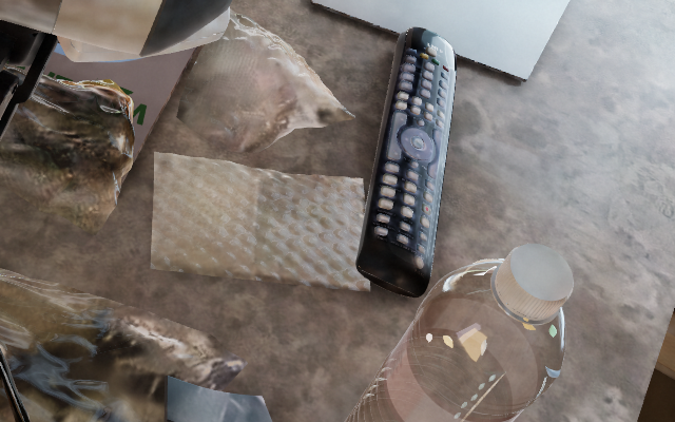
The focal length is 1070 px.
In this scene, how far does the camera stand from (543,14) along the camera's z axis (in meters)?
0.842

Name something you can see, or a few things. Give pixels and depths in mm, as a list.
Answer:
- flat translucent packet (323,240): 641 mm
- black remote control (422,117): 703 mm

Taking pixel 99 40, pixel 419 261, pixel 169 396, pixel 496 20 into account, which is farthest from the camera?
pixel 496 20

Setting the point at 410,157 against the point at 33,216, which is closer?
the point at 33,216

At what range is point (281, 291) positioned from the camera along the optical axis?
624 mm

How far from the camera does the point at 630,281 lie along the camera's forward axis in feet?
2.323

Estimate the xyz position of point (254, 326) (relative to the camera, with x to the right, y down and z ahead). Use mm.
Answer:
(-47, 65, 606)

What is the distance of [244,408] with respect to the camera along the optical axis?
0.542 metres

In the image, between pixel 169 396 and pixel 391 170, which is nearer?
pixel 169 396

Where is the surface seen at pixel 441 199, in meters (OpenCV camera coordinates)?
(0.068, -0.007, 0.703)

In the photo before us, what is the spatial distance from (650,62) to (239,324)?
0.433m

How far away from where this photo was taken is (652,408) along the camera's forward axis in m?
1.347

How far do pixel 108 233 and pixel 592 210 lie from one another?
330 mm

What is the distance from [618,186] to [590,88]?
0.094 m

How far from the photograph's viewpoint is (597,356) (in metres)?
0.663

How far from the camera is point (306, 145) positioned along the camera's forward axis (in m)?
0.697

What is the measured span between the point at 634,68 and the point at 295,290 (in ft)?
1.219

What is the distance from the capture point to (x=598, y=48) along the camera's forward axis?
0.845 metres
